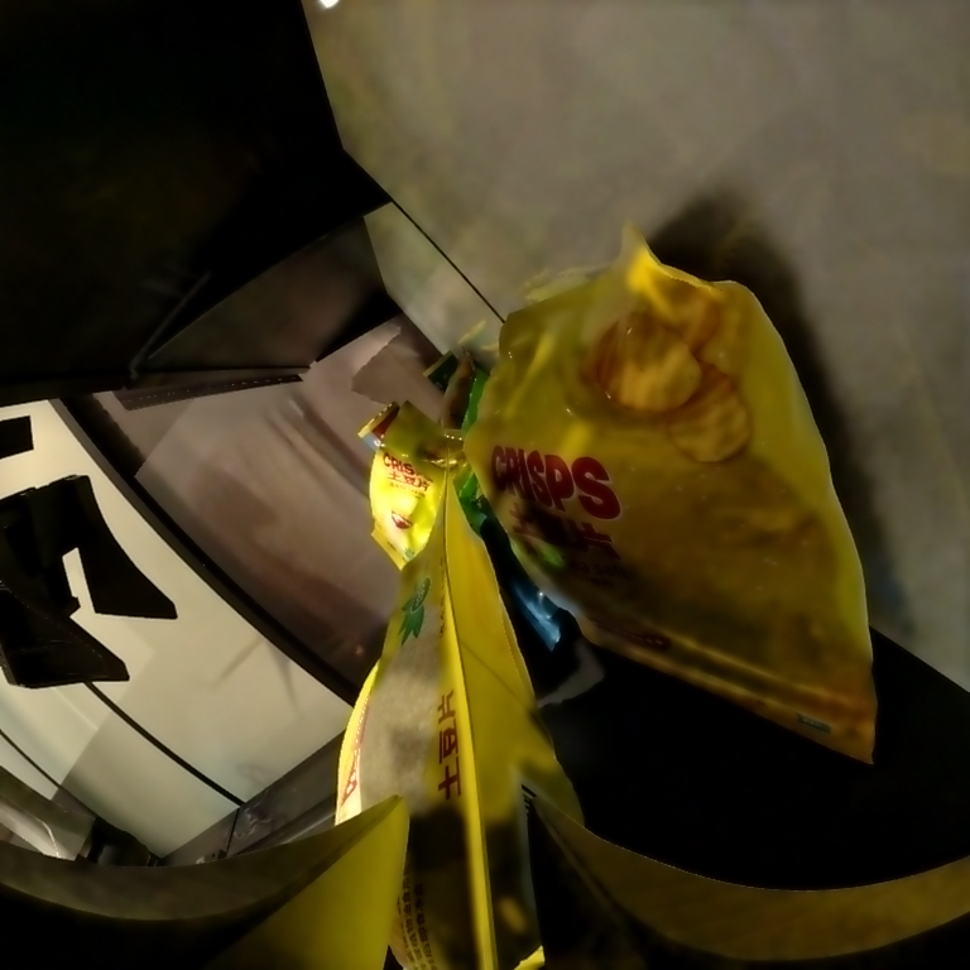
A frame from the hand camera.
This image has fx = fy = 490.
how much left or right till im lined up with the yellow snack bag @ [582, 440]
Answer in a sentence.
The left/right displacement of the yellow snack bag @ [582, 440] relative to the tool tip is 33 mm right.
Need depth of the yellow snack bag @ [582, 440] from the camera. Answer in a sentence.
Measured from the camera, the yellow snack bag @ [582, 440] is 144 mm away.
